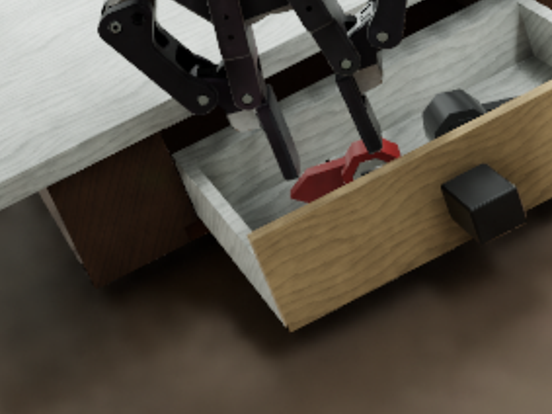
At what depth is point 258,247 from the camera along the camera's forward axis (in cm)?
69.3

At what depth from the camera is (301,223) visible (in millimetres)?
696

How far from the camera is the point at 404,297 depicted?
73.0 centimetres

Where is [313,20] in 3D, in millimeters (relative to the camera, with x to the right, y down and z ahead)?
(15, -74, 694)

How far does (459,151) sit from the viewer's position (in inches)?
27.87

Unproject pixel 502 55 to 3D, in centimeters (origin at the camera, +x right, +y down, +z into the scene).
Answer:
(10.7, -7.1, 82.7)

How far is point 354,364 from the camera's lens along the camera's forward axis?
701 mm

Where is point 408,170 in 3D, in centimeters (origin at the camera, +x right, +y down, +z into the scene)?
(5.3, -1.5, 70.3)

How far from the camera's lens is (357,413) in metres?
0.671

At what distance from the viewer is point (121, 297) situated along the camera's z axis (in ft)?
2.678

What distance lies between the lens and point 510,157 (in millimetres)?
717

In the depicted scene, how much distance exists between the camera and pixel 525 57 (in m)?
0.832
